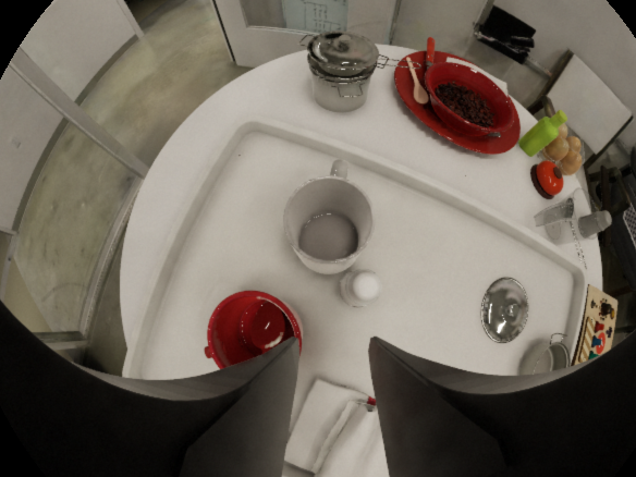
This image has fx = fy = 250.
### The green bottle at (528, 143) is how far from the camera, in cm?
31.9

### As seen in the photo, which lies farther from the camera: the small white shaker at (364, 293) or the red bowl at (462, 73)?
red bowl

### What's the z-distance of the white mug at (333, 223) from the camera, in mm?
310

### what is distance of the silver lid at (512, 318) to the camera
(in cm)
26.4

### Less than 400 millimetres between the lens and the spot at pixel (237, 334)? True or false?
true

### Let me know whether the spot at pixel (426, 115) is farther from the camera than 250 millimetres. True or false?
true

